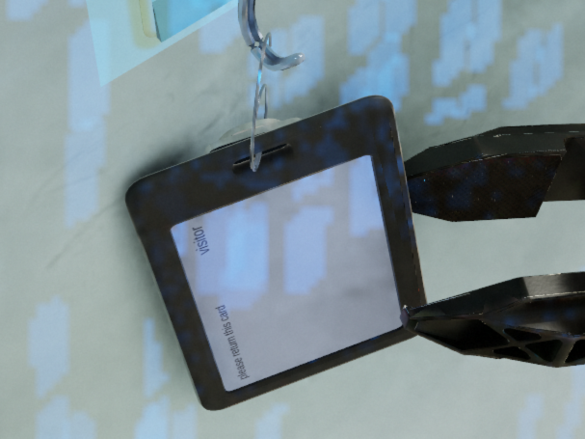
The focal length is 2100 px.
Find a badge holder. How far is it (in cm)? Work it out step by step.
Pixel: (306, 205)
Opposite edges: (145, 257), (403, 162)
Apparent size = √((403 - 145)² + (257 - 162)²) = 275 px
Real size ≈ 6.8 cm
Depth = focal length × real size / apparent size = 2100 × 6.8 / 275 = 51.9 cm
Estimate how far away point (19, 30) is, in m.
0.427
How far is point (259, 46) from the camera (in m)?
0.475
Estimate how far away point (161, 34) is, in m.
0.458
